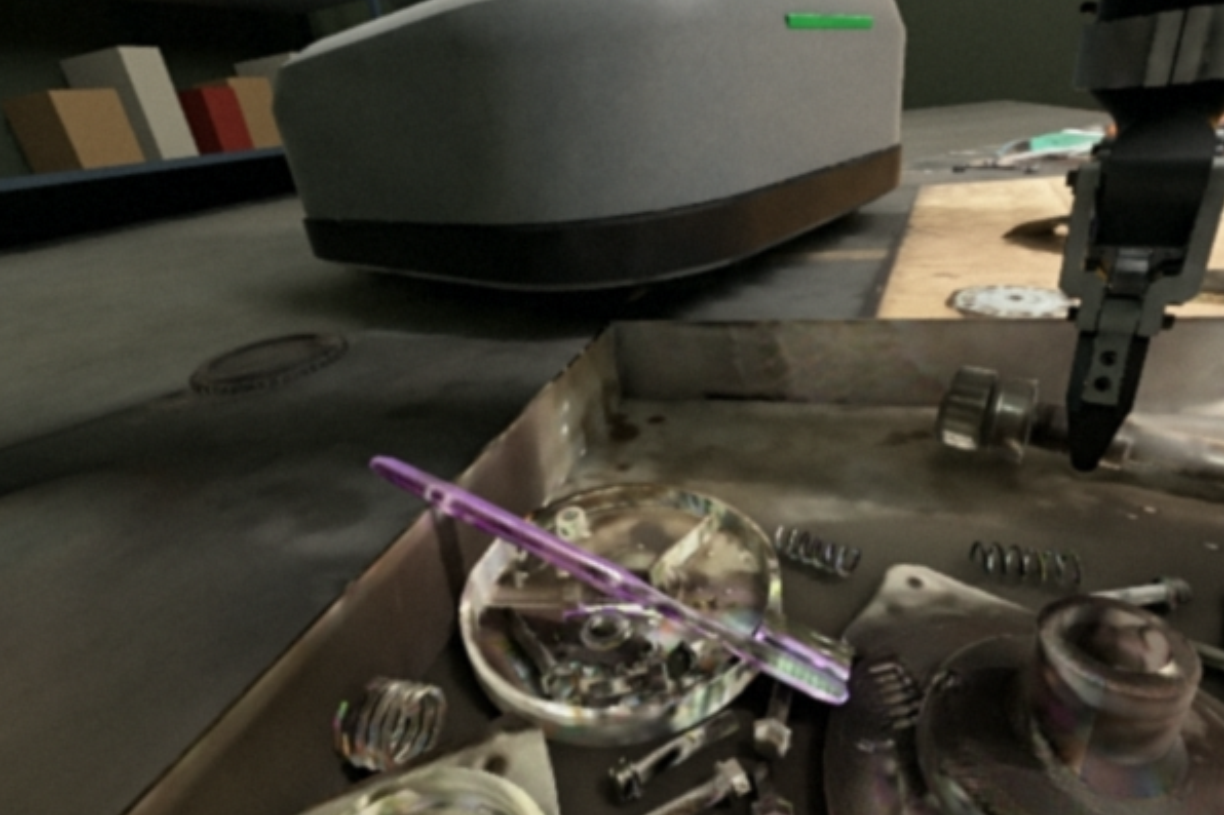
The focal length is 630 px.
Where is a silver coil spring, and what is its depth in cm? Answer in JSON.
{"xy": [409, 707], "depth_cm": 16.8}
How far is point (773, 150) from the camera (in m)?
0.507
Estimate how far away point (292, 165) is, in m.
0.674
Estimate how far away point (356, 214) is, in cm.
62.0
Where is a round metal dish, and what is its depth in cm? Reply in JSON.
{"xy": [617, 645], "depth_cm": 20.1}
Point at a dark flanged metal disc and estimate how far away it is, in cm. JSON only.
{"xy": [988, 760], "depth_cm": 13.1}
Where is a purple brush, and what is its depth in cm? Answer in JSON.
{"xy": [816, 670], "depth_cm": 17.3}
